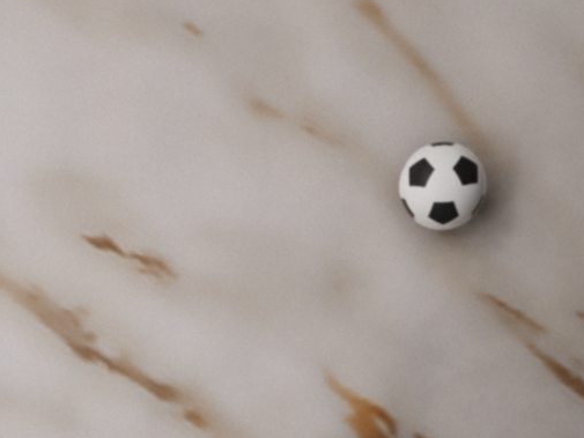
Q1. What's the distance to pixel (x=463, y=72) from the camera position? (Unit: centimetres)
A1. 20 cm.

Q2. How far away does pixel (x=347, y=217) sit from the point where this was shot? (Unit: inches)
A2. 8 in.

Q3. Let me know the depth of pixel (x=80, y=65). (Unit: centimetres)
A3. 23 cm.

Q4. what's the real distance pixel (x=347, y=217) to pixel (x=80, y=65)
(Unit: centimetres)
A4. 13 cm.

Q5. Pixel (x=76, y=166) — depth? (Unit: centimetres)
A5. 23 cm.

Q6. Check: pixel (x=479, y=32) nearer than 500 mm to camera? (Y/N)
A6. Y.

